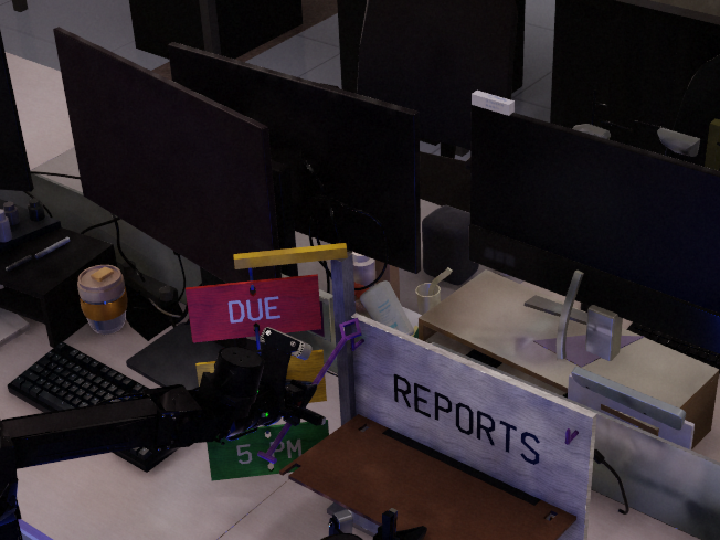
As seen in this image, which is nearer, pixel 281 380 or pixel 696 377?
pixel 281 380

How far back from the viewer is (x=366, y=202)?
2318 millimetres

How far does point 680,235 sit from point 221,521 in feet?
2.771

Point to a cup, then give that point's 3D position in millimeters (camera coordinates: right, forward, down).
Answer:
(102, 289), at (-477, 2452, 37)

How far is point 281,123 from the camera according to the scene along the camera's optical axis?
2350mm

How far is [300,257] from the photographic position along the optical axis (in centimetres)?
189.4

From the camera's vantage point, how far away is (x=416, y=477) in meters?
1.924

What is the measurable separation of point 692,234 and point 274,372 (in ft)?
2.226

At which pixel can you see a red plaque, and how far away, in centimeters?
(231, 303), 192.7 centimeters

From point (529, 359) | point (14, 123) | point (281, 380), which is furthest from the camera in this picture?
point (14, 123)

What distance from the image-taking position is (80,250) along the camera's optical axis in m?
2.553

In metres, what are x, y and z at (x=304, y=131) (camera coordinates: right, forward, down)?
(-0.098, 2.326, -0.243)

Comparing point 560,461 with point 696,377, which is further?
point 696,377

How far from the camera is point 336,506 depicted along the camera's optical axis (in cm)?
209.4

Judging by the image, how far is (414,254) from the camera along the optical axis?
90.88 inches

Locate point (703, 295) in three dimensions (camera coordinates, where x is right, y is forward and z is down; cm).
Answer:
(53.2, 203.1, 3.9)

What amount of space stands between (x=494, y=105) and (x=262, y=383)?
621 mm

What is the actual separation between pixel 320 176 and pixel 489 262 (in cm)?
34.2

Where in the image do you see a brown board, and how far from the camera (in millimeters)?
(400,479), 1918 millimeters

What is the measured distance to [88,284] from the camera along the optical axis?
8.093ft
